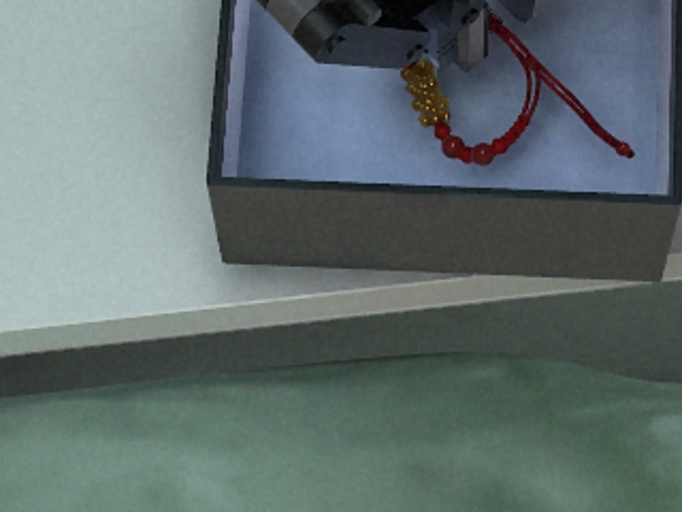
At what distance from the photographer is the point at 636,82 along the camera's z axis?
0.725 meters

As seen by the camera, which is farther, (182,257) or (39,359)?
(39,359)

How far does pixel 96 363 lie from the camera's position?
0.783 m

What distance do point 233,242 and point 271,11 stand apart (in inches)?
4.06

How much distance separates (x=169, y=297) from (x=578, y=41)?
131 millimetres

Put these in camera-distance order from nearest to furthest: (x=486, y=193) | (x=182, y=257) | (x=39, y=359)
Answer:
(x=486, y=193) < (x=182, y=257) < (x=39, y=359)

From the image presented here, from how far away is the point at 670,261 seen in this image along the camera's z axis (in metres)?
0.714

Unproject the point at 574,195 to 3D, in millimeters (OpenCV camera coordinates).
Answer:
(57, -15, 654)

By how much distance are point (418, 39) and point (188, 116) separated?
0.339 ft

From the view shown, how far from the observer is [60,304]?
0.711 meters

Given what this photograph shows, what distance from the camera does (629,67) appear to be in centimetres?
72.7

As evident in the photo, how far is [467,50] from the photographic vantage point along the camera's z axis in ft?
2.248

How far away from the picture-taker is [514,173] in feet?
2.352

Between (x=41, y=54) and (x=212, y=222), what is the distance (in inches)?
2.71

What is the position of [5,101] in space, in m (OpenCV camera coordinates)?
(-0.091, -0.042, 0.732)

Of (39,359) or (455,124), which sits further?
(39,359)

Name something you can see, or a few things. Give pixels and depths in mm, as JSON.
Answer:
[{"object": "red cord bracelet", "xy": [425, 82], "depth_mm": 717}]

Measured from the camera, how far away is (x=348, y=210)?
66.9cm
